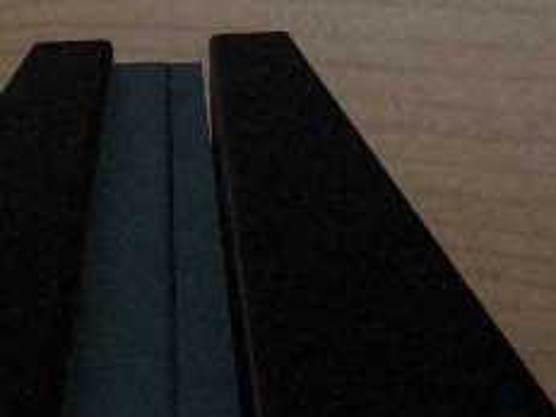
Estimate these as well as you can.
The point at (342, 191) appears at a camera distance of 4.4 cm.
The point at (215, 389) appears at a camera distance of 3.4 cm.
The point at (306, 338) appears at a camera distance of 3.4 cm.
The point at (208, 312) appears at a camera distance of 3.8 cm.
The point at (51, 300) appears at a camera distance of 3.6 cm.
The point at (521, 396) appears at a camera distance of 3.1 cm.
